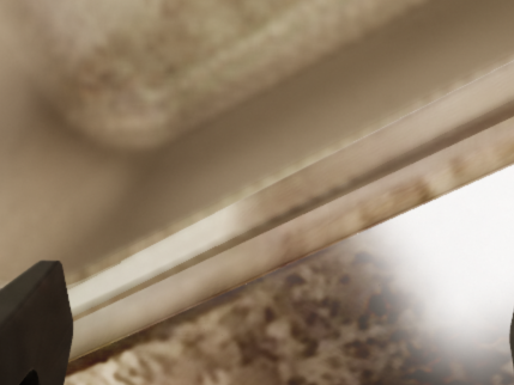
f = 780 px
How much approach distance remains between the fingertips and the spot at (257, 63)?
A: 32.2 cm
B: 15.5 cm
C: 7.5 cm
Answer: A
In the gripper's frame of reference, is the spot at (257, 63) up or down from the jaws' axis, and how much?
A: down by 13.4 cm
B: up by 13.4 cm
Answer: A
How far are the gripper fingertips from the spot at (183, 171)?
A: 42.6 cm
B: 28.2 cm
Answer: B
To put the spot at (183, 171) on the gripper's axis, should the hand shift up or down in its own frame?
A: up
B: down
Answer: B
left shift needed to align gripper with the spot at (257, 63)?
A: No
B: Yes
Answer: B
